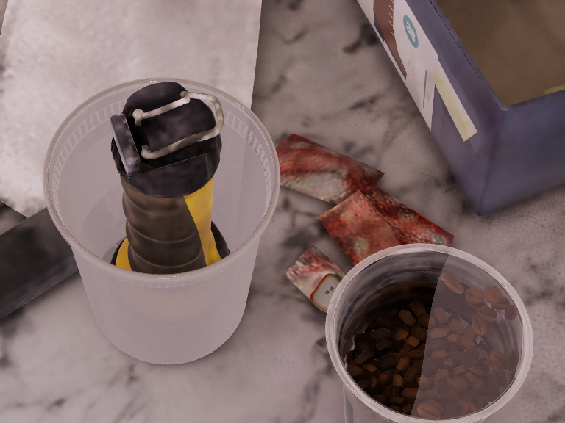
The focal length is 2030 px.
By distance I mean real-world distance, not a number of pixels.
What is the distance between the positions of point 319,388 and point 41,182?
199 mm

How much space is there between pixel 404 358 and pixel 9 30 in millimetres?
335

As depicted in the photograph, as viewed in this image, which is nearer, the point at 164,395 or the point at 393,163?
the point at 164,395

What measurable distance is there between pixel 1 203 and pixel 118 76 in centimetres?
10.1

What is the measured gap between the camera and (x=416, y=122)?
1.188m

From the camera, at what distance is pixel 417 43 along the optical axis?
1135 mm

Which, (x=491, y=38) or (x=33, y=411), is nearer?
(x=33, y=411)

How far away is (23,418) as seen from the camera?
1087 millimetres

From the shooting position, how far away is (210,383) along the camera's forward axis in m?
1.101

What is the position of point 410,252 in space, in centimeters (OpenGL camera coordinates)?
(6.4, -2.0, -100.4)

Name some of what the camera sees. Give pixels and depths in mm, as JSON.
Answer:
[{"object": "coffee bean", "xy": [390, 363], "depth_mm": 1015}]

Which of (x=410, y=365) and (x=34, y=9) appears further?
(x=34, y=9)

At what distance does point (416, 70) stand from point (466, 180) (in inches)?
2.71

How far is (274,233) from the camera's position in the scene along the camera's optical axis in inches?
45.21

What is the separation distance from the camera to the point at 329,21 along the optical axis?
1.222 meters

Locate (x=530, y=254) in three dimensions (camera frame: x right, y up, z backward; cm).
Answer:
(14.0, -2.4, -114.7)

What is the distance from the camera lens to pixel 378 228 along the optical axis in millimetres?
1138

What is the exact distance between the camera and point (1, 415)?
108.8cm
